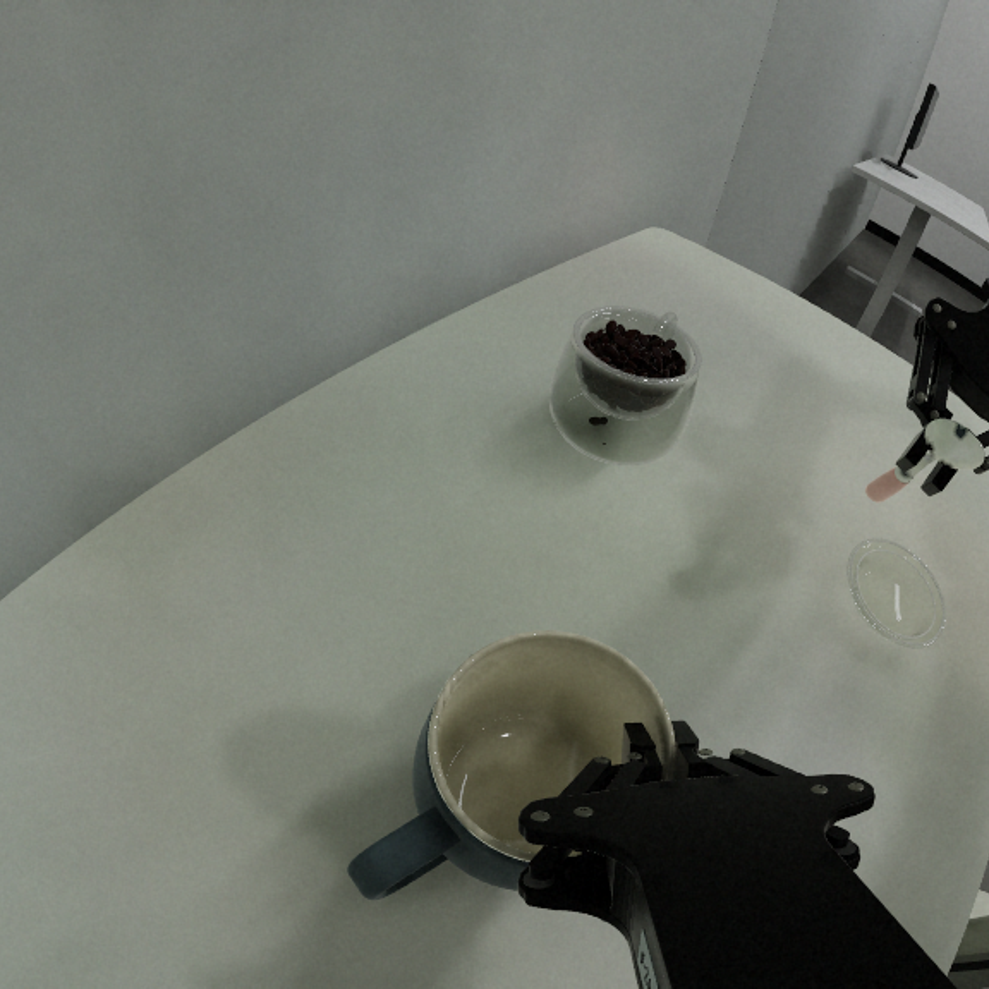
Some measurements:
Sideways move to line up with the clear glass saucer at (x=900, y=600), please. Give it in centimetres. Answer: Approximately 23.0 centimetres to the right.
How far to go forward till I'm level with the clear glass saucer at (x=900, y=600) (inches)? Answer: About 6.9 inches along the axis.
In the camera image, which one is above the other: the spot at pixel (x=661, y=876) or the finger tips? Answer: In the camera image, the finger tips are above the spot at pixel (x=661, y=876).
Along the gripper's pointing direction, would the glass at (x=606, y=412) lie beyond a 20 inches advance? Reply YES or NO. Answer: NO
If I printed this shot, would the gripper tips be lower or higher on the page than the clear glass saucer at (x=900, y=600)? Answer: In the shot, the gripper tips appear lower than the clear glass saucer at (x=900, y=600).
